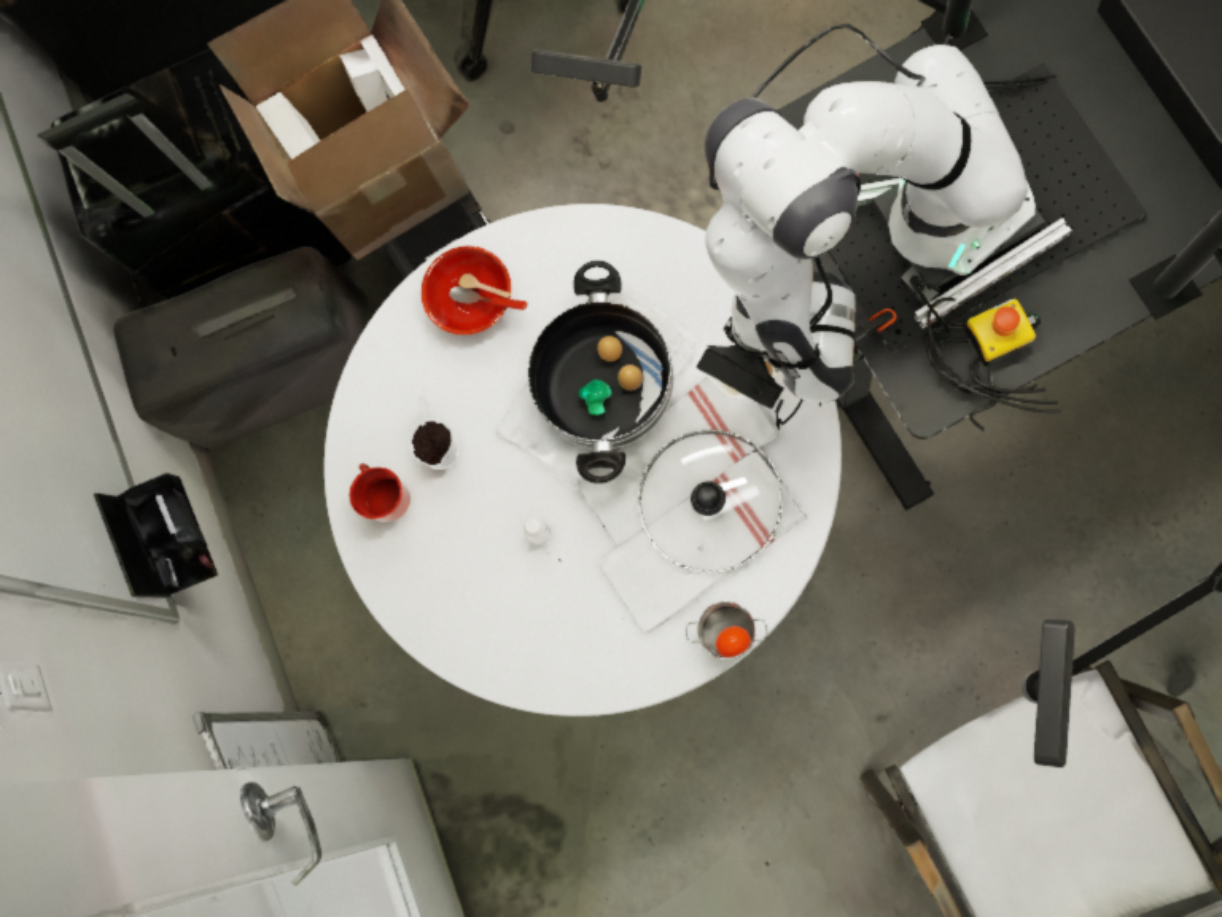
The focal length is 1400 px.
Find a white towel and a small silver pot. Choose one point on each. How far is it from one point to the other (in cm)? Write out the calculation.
White towel: at (654, 597), depth ≈ 235.7 cm
Small silver pot: at (718, 623), depth ≈ 234.3 cm
Gap in the image plane ≈ 11.4 cm
Depth gap = 235.7 − 234.3 = 1.4 cm
Total distance = √(gap in the image plane² + depth gap²) = √(11.4² + 1.4²) = 11.5 cm
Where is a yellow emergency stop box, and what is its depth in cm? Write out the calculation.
Pixel: (998, 347)
Edges: (973, 345), (1037, 315)
Size in the image = √((1037 − 973)² + (345 − 315)²) = 71 px
Physical size ≈ 10.7 cm
Distance = focal length × physical size ÷ size in the image = 1400 × 10.7 ÷ 71 = 211.0 cm
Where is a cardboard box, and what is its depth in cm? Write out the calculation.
Pixel: (298, 70)
Edges: (261, 163), (440, 61)
Size in the image = √((440 − 261)² + (163 − 61)²) = 206 px
Physical size ≈ 36.0 cm
Distance = focal length × physical size ÷ size in the image = 1400 × 36.0 ÷ 206 = 244.7 cm
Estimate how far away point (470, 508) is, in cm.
243.5
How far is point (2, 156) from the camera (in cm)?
276.6
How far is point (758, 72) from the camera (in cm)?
326.6
